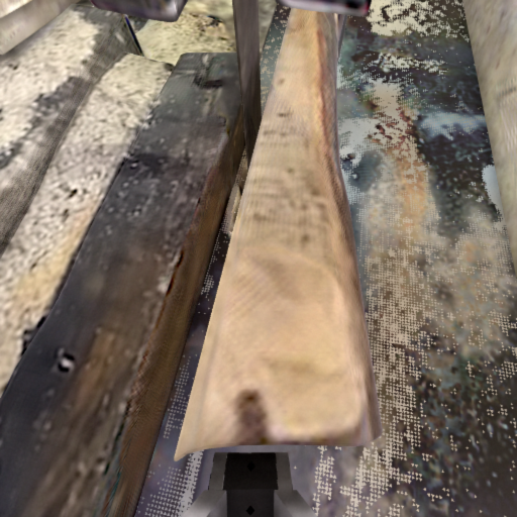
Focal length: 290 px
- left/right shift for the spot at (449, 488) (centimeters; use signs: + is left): -11.7
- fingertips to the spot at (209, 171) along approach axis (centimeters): 12.5
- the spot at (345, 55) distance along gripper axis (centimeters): 29.5
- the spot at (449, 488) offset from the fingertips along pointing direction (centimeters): 4.4
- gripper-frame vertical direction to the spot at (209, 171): up
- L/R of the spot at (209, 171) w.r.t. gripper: left
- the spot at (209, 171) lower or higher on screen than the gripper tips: higher
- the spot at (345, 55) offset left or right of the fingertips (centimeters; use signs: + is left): -10.9
